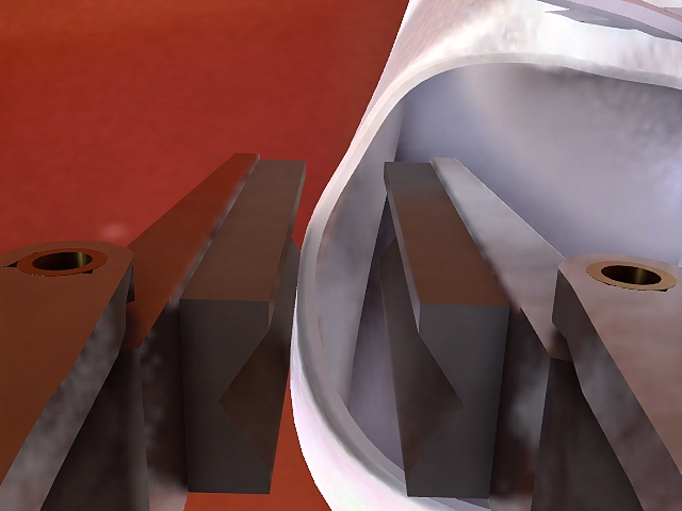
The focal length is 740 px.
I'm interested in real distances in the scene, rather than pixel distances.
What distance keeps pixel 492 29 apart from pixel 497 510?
6.6 cm

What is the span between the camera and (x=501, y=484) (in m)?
0.063

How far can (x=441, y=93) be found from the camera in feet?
0.459

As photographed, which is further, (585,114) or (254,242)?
(585,114)

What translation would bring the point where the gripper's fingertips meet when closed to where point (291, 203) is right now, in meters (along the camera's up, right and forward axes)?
(0.001, -0.007, -0.028)

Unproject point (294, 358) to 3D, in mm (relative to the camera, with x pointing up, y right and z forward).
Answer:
(-12, -5, 86)

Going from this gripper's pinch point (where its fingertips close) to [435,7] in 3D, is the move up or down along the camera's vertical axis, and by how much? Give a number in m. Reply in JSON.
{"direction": "up", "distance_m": 0.034}

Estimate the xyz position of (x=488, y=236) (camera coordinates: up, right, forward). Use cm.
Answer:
(0.2, 1.6, 7.8)

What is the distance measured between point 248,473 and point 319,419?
0.013 metres

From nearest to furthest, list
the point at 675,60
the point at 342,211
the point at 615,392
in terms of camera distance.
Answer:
the point at 615,392 → the point at 675,60 → the point at 342,211

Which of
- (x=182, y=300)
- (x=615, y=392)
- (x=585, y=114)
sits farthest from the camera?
(x=585, y=114)

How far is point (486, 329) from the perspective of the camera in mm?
63

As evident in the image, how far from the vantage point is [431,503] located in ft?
0.235

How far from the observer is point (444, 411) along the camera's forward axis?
0.068 m

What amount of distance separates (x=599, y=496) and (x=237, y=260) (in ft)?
0.125

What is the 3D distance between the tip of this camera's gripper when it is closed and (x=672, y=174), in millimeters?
59

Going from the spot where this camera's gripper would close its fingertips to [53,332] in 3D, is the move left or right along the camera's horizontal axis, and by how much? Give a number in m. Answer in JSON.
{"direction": "left", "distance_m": 0.016}

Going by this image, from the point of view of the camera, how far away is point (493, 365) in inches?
2.51

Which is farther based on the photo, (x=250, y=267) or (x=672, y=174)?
(x=672, y=174)

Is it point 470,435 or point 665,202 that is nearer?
point 470,435

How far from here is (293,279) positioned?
0.110 meters

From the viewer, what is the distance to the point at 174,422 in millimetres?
61

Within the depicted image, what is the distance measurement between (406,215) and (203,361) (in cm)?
3.5

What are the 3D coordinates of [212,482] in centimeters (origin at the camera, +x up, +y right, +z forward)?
(-2.1, -1.2, 6.8)

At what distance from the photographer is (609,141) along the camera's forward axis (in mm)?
133

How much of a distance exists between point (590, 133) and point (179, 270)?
0.308 feet
